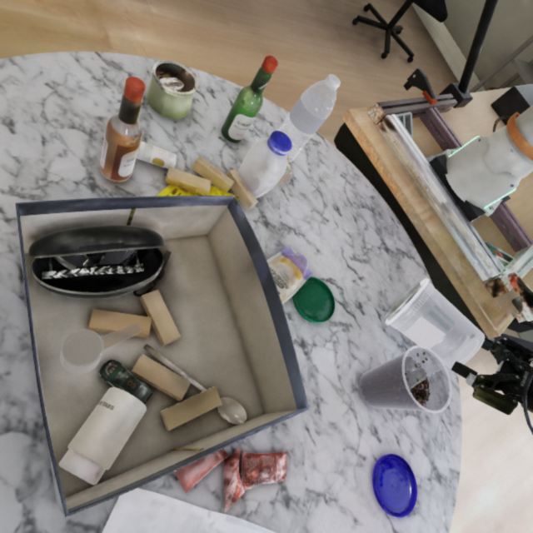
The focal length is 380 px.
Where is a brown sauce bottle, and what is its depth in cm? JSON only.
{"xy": [124, 152], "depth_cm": 54.0}
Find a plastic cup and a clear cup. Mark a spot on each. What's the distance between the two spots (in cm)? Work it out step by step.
Plastic cup: at (399, 370), depth ≈ 56.1 cm
Clear cup: at (454, 341), depth ≈ 65.0 cm
Offset across the image ≈ 12.9 cm
Depth offset = 65.0 - 56.1 = 8.9 cm
Total distance = √(offset across the image² + depth offset²) = √(12.9² + 8.9²) = 15.7 cm
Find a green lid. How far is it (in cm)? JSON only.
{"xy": [312, 293], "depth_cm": 68.6}
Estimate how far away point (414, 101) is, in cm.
101.0
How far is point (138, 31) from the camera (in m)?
1.841
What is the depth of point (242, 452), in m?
0.512
